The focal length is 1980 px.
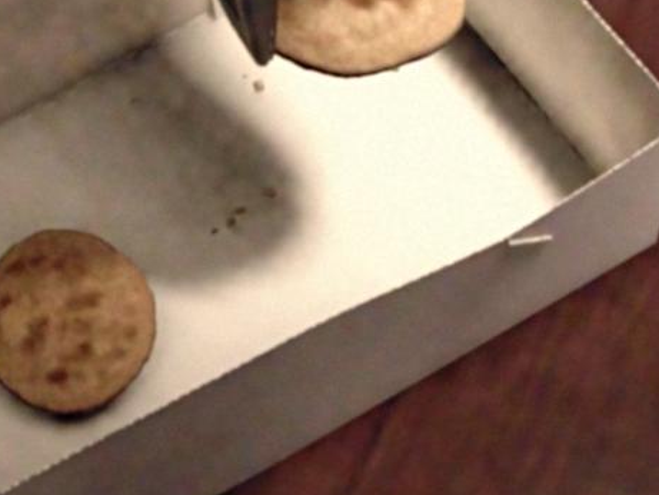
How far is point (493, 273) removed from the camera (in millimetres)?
371

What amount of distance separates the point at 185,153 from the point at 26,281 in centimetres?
4.9

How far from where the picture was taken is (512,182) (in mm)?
421

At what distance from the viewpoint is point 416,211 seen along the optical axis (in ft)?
1.366

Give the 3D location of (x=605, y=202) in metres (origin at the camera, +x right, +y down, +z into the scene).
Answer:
(0.053, -0.009, 0.378)

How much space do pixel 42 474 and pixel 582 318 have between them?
0.126 metres

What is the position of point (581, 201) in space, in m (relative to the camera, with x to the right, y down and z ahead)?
(0.047, -0.009, 0.369)

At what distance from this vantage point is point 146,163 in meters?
0.420

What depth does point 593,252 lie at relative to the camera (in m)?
0.398

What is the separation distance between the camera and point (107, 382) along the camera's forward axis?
1.260 ft

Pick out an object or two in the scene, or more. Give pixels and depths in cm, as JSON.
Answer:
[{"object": "round cookie", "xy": [350, 5], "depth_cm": 34.7}]

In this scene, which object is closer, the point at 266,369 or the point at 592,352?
the point at 266,369

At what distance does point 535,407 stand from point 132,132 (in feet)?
0.343

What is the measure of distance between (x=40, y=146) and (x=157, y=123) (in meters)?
0.025

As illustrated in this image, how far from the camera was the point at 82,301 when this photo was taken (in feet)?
1.286

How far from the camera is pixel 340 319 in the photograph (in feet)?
1.151
